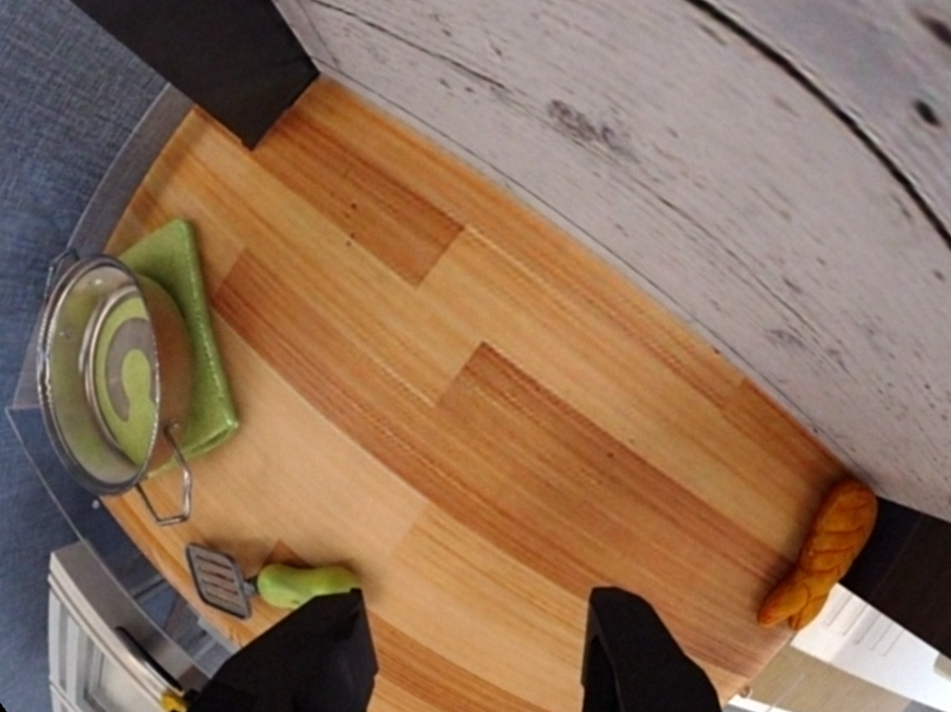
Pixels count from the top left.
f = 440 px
Tell me the gap between the fingertips and the silver metal pot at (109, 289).
1: 21.8 cm 2: 36.8 cm 3: 12.9 cm
1
Please say whether the spatula lies to the right of the robot's hand.
1: No 2: Yes
1
how much further forward from the gripper tips to point (328, 391)
1: 16.2 cm 2: 7.6 cm
2
Does point (442, 670) appear on the left or right relative to the tool tip?
1: left 2: right
1
